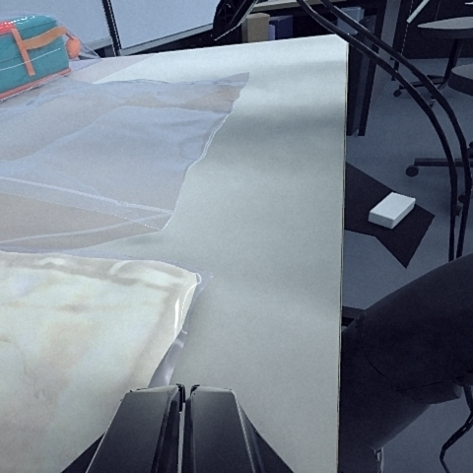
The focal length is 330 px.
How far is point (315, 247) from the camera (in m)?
0.147
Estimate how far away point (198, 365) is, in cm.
10.8
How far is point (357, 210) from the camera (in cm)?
146.7
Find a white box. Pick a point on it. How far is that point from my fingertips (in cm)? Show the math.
Where the fingertips would meet: at (186, 396), depth ≈ 7.6 cm
White box: at (390, 216), depth ≈ 132.0 cm
Forward = object depth - fingertip depth = 132.0 - 7.6 = 124.4 cm
Right of the fingertips ≈ 77.2 cm
Down from the fingertips ≈ -11.8 cm
Straight-line distance = √(forward² + right² + down²) = √(124.4² + 77.2² + (-11.8)²) = 146.9 cm
